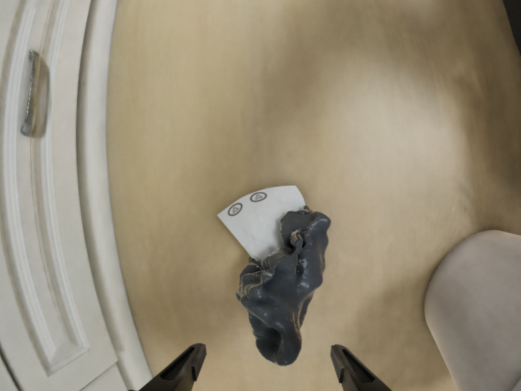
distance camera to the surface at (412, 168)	313 millimetres
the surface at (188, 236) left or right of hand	Left
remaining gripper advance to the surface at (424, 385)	170 millimetres
